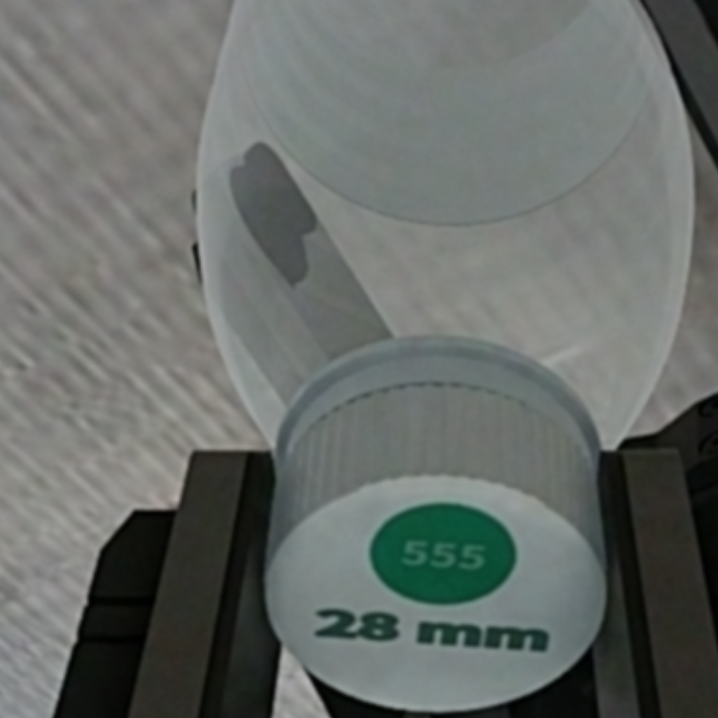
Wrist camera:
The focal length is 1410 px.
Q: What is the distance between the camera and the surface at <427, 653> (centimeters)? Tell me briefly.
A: The surface at <427, 653> sits 12.6 centimeters from the camera.
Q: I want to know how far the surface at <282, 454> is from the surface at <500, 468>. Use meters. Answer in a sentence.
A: In the real scene, the surface at <282, 454> and the surface at <500, 468> are separated by 0.028 meters, point to point.
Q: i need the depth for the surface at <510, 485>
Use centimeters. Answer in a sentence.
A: In this image, the depth of the surface at <510, 485> is roughly 11.5 centimeters.
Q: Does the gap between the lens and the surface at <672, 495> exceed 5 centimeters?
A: Yes.
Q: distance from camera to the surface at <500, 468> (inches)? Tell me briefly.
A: The surface at <500, 468> sits 4.5 inches from the camera.
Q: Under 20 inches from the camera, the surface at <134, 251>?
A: Yes.
